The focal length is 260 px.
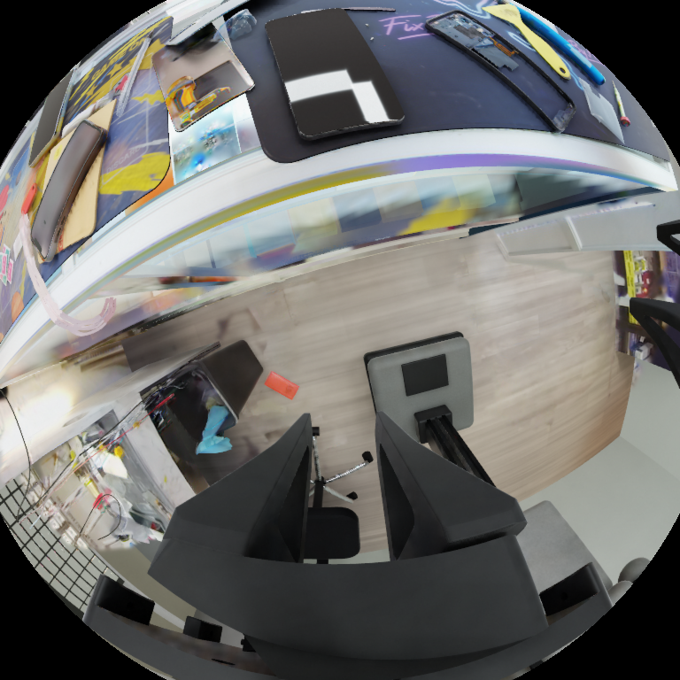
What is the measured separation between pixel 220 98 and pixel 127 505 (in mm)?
1134

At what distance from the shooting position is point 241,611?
0.024 m

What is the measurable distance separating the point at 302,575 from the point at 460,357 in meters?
1.161

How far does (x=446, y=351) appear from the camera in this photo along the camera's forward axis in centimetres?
105.7

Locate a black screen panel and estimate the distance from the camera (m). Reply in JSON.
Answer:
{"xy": [341, 71], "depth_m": 0.118}

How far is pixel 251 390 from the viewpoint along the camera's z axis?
1044mm

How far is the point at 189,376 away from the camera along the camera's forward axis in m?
1.005

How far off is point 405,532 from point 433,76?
0.289 m

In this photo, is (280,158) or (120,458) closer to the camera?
(280,158)

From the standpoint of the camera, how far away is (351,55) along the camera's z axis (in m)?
0.114

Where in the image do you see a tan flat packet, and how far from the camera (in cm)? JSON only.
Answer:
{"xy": [86, 206], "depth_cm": 13.9}

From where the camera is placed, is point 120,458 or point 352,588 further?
point 120,458

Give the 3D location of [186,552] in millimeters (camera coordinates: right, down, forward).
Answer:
(-28, 38, 31)

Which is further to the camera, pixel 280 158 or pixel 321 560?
pixel 321 560

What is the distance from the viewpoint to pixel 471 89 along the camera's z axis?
0.125 m

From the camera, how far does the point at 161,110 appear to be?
0.415ft

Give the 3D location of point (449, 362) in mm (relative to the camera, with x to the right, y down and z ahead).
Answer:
(472, 97, 1066)

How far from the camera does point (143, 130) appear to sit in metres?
0.130
